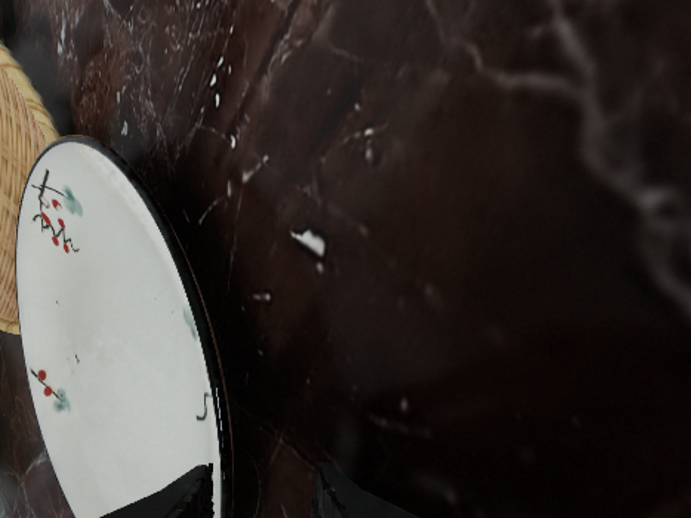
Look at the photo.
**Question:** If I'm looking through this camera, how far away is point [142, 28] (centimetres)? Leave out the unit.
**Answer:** 19.5

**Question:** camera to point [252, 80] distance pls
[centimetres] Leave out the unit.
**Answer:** 15.7

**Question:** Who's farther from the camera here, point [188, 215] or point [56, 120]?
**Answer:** point [56, 120]

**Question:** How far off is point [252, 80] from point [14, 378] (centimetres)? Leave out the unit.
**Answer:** 36.2

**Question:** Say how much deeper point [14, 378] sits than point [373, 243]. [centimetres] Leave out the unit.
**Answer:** 25.7

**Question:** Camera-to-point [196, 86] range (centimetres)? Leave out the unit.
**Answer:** 17.6

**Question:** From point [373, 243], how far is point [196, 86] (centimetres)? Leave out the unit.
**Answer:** 8.8

